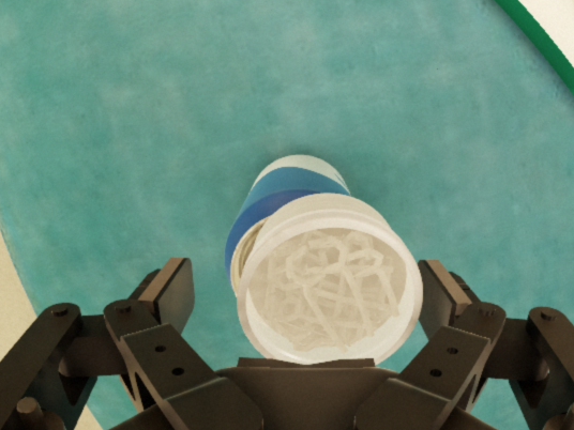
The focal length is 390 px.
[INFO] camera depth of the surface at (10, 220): 27.9 cm
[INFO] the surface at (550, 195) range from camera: 25.6 cm
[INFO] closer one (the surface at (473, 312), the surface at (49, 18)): the surface at (473, 312)
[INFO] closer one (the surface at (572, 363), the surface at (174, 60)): the surface at (572, 363)
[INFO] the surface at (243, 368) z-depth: 8.2 cm
